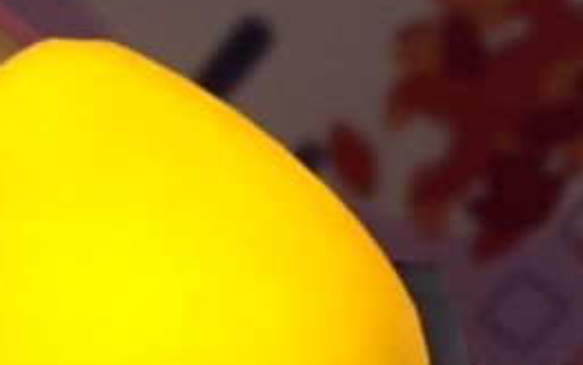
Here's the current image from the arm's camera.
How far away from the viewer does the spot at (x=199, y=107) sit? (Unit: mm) Roughly 119 mm.
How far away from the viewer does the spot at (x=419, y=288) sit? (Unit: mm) Roughly 134 mm.
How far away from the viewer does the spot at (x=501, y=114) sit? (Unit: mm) Roughly 196 mm.
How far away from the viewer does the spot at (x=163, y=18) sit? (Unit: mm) Roughly 188 mm.
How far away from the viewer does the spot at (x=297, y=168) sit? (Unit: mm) Roughly 121 mm.
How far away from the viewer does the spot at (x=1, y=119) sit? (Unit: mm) Roughly 115 mm.
